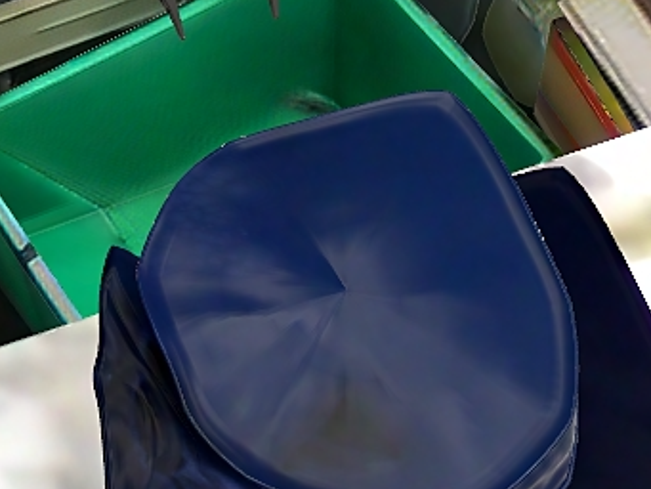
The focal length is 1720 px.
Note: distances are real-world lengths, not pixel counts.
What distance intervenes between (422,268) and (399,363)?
4.16 inches

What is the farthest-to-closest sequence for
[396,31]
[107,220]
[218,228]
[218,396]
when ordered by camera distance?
[107,220] > [396,31] > [218,228] > [218,396]

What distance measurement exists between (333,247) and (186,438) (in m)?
0.222

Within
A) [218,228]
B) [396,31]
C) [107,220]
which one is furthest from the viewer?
[107,220]

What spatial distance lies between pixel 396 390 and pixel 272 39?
1.288 meters

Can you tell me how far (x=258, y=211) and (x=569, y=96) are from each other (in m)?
0.927

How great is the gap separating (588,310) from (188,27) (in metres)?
1.054

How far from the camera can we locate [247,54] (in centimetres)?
271.5

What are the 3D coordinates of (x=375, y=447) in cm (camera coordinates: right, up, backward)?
(4.3, -17.6, -149.5)

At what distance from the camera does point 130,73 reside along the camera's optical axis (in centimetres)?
259.5

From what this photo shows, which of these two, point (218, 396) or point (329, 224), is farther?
point (329, 224)

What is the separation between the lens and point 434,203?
164.8 centimetres

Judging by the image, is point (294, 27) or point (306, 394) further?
point (294, 27)

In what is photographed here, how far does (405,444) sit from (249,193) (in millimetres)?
312

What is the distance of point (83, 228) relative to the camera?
111.04 inches

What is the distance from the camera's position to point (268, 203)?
1.651 meters

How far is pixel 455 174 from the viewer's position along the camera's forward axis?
5.500 ft

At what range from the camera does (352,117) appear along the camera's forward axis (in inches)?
68.36

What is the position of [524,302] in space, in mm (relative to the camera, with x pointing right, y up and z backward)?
(183, -54, -1584)

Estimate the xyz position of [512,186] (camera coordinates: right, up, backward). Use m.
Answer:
(0.182, 0.057, -1.671)

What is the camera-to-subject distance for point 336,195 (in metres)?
1.651

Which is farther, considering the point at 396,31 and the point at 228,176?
the point at 396,31

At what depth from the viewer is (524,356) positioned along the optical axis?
5.074ft
